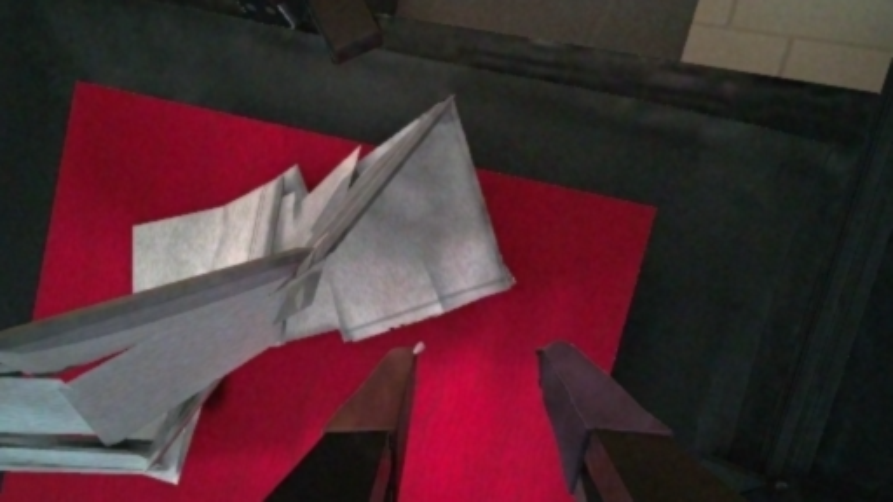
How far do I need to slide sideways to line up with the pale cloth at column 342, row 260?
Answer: left by 65 mm
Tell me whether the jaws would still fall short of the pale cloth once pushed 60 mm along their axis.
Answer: yes
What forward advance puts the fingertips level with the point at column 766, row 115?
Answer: 224 mm
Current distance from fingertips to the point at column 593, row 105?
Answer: 278 mm
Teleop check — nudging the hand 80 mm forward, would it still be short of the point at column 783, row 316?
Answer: yes
